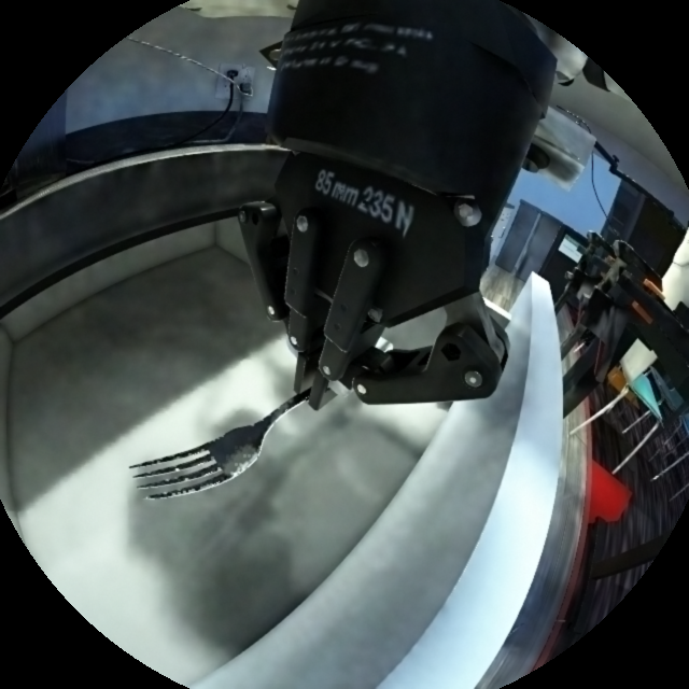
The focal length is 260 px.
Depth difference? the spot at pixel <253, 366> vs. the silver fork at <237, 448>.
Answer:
0.106 meters
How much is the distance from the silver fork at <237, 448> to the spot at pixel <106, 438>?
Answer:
0.139 meters
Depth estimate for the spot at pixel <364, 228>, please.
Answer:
0.071 meters
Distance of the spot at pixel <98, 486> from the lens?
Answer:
0.109 meters
